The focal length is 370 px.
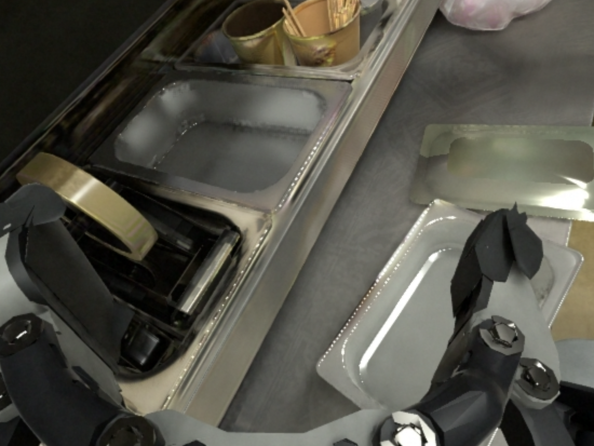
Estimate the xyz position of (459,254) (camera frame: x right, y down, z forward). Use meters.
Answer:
(0.215, 0.042, 0.493)

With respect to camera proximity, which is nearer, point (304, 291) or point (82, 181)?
point (82, 181)

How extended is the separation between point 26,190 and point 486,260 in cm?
12.1

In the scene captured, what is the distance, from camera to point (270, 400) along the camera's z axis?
0.45 metres

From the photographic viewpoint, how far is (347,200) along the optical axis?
59.7 cm

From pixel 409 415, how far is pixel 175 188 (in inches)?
12.61

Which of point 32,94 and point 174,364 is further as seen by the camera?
point 32,94

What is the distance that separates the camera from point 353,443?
0.206 ft

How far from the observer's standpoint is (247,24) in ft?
1.53

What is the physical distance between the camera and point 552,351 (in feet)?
0.28

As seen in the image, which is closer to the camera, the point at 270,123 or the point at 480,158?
the point at 270,123

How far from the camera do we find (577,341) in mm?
915

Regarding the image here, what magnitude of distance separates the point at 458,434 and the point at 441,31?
884mm

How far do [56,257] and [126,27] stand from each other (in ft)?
2.07

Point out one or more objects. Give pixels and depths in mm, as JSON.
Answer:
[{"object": "wooden stirrers", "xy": [336, 11], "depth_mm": 397}, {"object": "rectangular grey pan", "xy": [233, 139], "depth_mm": 470}]

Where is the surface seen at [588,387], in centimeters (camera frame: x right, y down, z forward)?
(65.2, 36.9, 83.6)

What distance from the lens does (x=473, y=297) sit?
0.10 meters

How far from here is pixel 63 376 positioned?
6.3 centimetres
